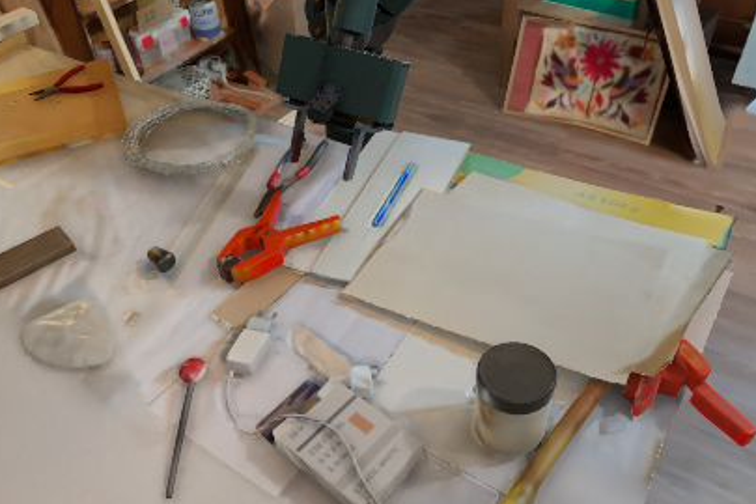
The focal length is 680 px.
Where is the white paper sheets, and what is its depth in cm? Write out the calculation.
Location: (456, 258)
Opposite edges: (390, 239), (649, 319)
Span in pixels = √((649 - 390)² + (319 - 239)²) = 271 px
Actual span ≈ 29.8 cm
Distance from the camera = focal length × actual span / span in pixels = 680 × 29.8 / 271 = 74.8 cm
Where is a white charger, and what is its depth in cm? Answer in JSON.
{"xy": [243, 353], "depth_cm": 69.9}
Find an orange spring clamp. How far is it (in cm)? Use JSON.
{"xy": [245, 238], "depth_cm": 83.6}
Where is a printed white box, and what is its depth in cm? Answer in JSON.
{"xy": [378, 454], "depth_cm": 59.7}
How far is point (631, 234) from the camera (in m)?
0.79
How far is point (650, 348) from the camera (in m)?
0.65
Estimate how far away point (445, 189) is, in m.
0.90
